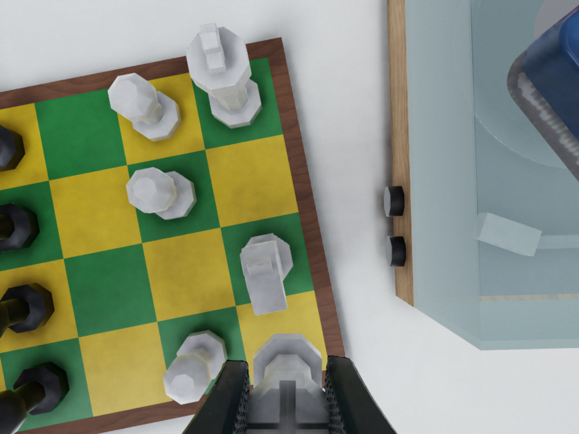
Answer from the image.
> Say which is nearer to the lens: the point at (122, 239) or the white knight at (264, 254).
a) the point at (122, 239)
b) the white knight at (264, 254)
b)
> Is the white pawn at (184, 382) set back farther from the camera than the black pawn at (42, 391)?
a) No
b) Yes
a)
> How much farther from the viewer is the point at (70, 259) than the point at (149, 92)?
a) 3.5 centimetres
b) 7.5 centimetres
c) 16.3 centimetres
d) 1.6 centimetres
a)
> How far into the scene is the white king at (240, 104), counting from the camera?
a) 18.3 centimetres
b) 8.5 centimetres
a)
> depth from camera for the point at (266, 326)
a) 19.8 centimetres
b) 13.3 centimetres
a)
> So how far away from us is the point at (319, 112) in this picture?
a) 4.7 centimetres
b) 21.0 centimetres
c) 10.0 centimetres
b)
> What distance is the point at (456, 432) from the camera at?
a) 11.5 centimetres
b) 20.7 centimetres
b)
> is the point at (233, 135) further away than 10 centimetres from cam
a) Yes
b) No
a)
